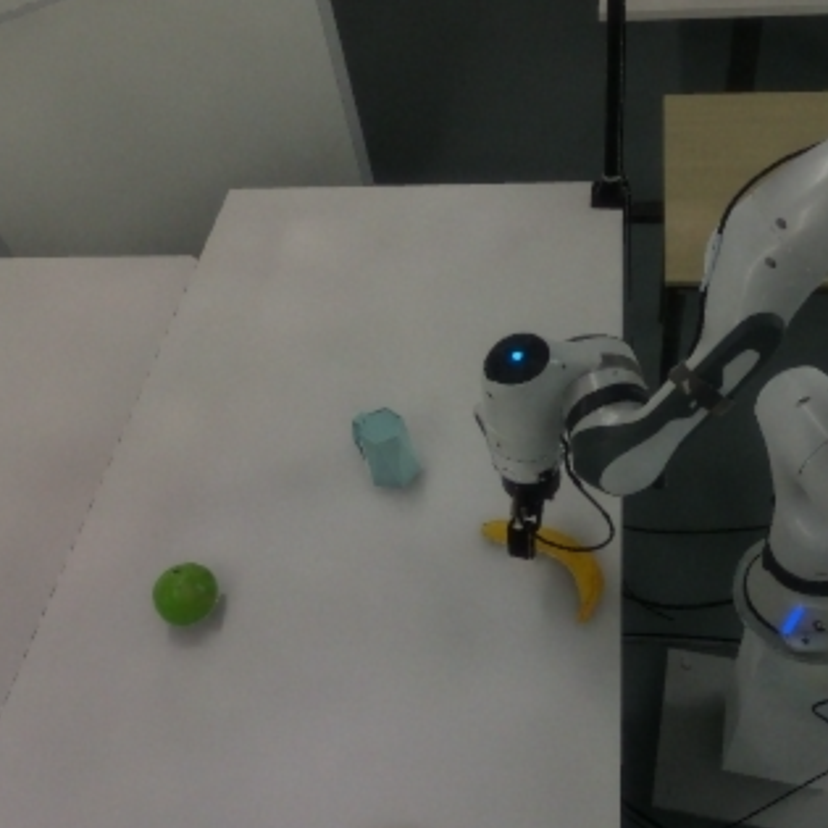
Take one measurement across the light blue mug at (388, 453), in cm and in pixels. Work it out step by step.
Real size ≈ 12.1 cm
Endpoints: (371, 413), (403, 485)
Size in pixels = √((403 − 371)² + (485 − 413)²) = 79 px
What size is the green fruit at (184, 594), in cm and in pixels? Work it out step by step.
Real size ≈ 8.1 cm
Endpoints: (153, 594), (217, 594)
Size in pixels = 217 − 153 = 64 px
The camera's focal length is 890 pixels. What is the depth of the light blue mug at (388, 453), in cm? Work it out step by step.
Distance from the camera = focal length × real size / size in pixels = 890 × 12.1 / 79 = 136.3 cm
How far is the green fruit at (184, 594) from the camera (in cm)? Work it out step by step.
Distance from the camera = focal length × real size / size in pixels = 890 × 8.1 / 64 = 112.6 cm
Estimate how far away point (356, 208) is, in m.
1.749
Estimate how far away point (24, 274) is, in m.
1.727
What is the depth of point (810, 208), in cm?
79.6
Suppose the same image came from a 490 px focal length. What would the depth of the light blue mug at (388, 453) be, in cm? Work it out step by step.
Distance from the camera = focal length × real size / size in pixels = 490 × 12.1 / 79 = 75.1 cm
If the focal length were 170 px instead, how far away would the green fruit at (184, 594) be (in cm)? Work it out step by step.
Distance from the camera = focal length × real size / size in pixels = 170 × 8.1 / 64 = 21.5 cm
